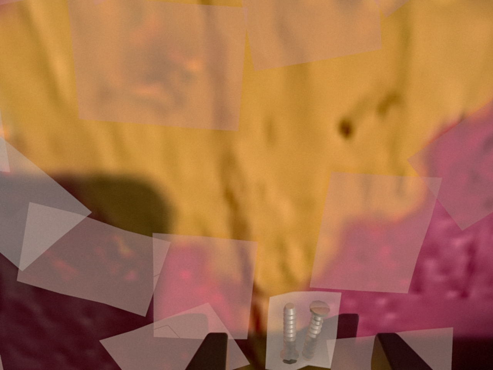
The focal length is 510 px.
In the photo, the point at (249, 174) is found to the left of the gripper.
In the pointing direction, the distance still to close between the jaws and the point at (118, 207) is 0.3 inches.
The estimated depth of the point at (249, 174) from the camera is 3.8 inches.
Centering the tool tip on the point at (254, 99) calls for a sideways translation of 0.4 inches left.
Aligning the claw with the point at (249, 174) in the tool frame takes 0.4 inches left and 1.4 inches up.
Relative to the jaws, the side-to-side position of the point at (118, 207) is 1.4 inches left.
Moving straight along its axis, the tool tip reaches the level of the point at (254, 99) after 0.3 inches.
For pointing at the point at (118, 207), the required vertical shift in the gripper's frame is up.
